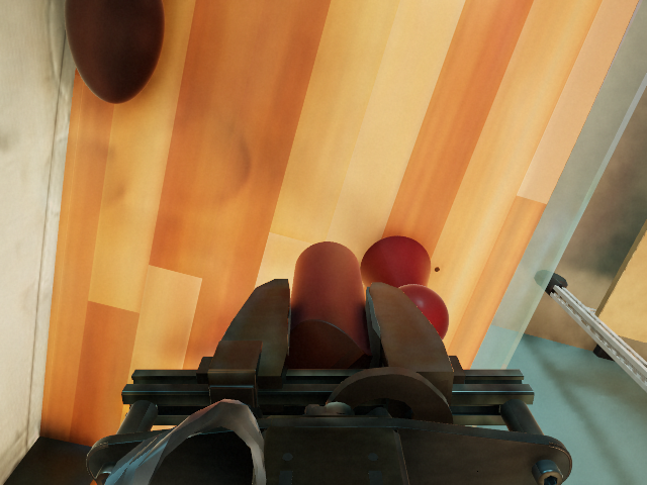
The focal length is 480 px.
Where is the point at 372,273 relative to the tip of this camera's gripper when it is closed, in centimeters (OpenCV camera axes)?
(2.4, -0.9, 8.9)

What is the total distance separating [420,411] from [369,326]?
1.31 inches

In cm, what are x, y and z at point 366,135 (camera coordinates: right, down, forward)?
(2.2, -5.4, 24.3)

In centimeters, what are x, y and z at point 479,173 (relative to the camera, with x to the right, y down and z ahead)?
(8.1, -3.6, 25.0)

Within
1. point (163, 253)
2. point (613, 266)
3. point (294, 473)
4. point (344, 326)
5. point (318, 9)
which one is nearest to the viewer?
point (294, 473)

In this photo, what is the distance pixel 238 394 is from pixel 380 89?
17.2 cm

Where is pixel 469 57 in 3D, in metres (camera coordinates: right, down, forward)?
(0.070, -0.089, 0.230)

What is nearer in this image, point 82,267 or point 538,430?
point 538,430

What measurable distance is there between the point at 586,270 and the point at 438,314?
2.569ft

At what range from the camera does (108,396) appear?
297mm

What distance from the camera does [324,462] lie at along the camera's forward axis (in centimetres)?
8.9

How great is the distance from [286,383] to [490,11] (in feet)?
0.643

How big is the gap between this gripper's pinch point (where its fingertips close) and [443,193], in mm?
121

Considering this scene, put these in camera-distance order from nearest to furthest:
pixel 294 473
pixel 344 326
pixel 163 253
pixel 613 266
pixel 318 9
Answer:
1. pixel 294 473
2. pixel 344 326
3. pixel 318 9
4. pixel 163 253
5. pixel 613 266

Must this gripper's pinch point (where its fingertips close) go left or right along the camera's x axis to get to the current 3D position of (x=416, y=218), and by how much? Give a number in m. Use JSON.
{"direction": "right", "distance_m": 0.048}

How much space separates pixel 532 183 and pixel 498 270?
0.168 feet

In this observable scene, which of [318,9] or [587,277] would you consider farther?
[587,277]

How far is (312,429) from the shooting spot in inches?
3.83

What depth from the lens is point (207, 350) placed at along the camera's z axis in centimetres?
28.6

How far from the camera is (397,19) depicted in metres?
0.224

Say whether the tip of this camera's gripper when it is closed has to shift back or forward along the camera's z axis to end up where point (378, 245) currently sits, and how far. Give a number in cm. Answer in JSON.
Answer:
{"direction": "forward", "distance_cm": 9.6}

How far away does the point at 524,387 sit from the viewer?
11.8 centimetres

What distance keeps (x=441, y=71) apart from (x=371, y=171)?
0.192ft

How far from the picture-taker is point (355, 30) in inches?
8.90

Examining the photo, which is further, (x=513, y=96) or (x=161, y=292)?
(x=161, y=292)

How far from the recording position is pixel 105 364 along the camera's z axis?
0.289 metres

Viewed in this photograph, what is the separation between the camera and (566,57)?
231mm
